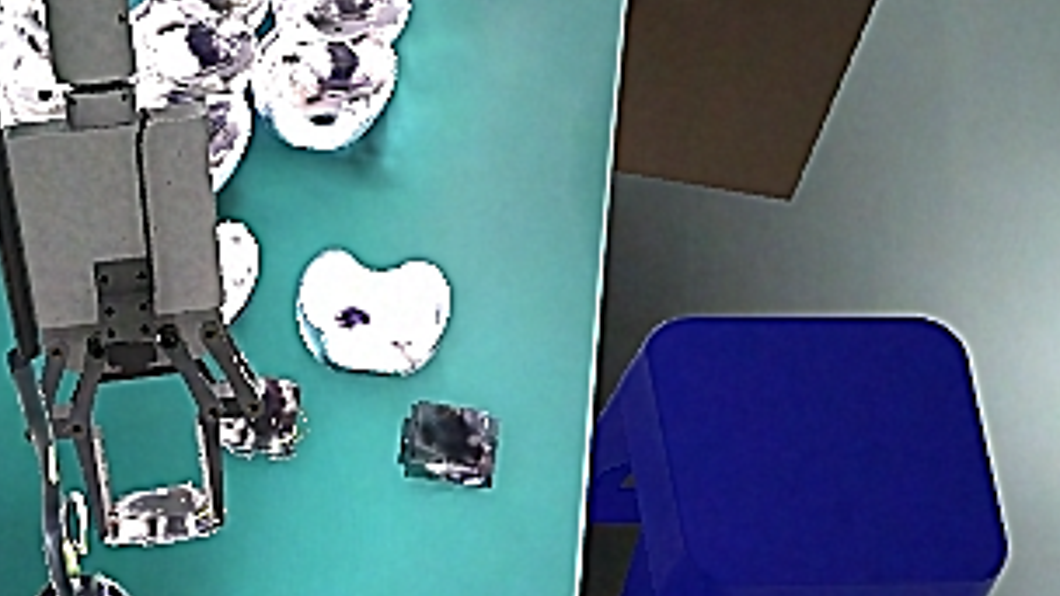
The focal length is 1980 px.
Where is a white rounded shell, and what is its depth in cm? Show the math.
Location: (336, 109)
Opposite edges: (312, 145), (328, 38)
Span in pixels = sqrt((328 - 312)^2 + (145 - 38)^2) = 108 px
Physical span ≈ 7.5 cm
Depth = focal length * physical span / span in pixels = 1980 * 7.5 / 108 = 137.5 cm
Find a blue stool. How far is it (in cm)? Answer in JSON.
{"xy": [852, 461], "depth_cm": 159.3}
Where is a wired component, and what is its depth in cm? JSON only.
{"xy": [190, 507], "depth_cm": 100.9}
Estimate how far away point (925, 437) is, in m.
1.61
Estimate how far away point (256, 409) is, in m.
0.99
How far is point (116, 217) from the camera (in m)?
0.94
